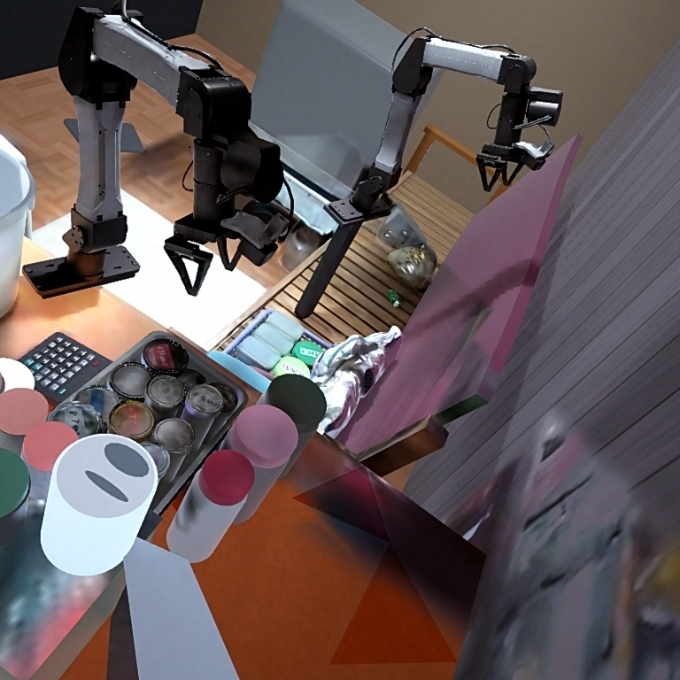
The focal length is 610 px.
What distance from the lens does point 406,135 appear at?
1.525 meters

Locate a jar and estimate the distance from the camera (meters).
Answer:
(195, 515), 0.782 meters

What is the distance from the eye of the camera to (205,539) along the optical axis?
815 millimetres

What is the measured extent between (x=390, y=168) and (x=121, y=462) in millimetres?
1176

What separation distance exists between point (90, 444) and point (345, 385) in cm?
95.4

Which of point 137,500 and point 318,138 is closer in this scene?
point 137,500

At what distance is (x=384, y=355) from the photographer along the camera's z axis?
66.50 inches

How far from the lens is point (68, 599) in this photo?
58.5cm

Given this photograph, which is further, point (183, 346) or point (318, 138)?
point (318, 138)

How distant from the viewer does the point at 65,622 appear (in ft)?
1.878

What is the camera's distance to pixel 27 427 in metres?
0.606

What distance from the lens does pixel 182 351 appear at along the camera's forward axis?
98.6 centimetres

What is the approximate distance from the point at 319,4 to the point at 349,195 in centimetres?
69.6

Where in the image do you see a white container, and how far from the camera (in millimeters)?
(104,478), 552 millimeters

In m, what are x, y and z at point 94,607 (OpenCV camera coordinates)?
(-0.249, 0.271, 0.619)

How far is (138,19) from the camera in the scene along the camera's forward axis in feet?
2.846

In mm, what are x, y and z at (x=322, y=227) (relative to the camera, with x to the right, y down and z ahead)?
(-73, -470, 2572)

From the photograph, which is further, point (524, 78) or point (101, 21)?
point (524, 78)

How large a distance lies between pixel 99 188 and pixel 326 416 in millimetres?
720
